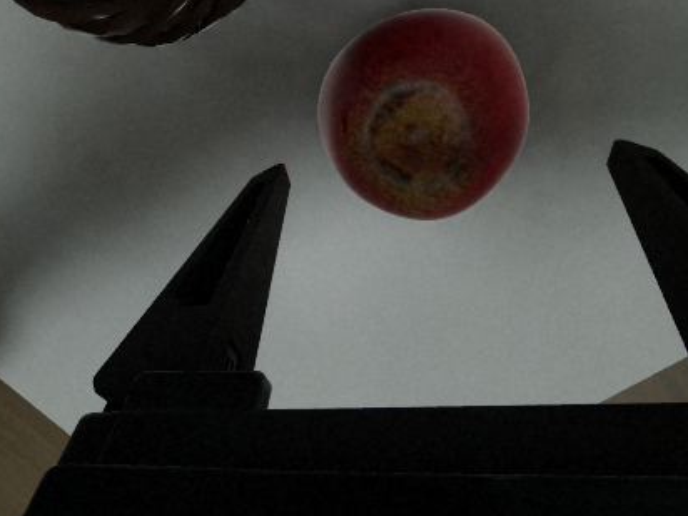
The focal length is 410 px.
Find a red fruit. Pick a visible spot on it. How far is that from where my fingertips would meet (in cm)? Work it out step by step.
Where the fingertips would meet: at (445, 164), depth ≈ 11.8 cm
Red fruit: at (458, 89), depth ≈ 12.0 cm
Ahead = object depth − fingertip depth = 12.0 − 11.8 = 0.2 cm
Right of the fingertips ≈ 0.4 cm
Down from the fingertips ≈ -2.2 cm
Total distance = √(ahead² + right² + down²) = √(0.2² + 0.4² + (-2.2)²) = 2.2 cm
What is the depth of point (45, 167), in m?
0.211
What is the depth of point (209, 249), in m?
0.091
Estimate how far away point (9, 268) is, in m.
0.231
